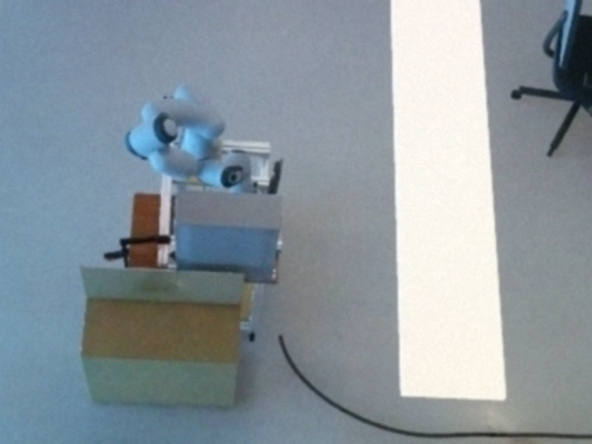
- depth from camera for the cardboard @ (176, 339)
Give it in centimeters.
- 459 cm
- Let me know the depth of the surface at (149, 390). Give it in centimeters.
- 490 cm
- Tell me how far into the scene the surface at (140, 292) sits, measured from the camera. Give it in centimeters.
- 458 cm
- If I'm looking through this camera, how far away is the surface at (94, 297)? Give it in centimeters.
- 464 cm
- what is distance between the cardboard @ (176, 339) and the surface at (140, 292)
Give it in centimeters.
- 24 cm
- How far would I have to move to get from the surface at (137, 346) to the surface at (149, 390) in a straight line? Give it in centimeters.
- 40 cm
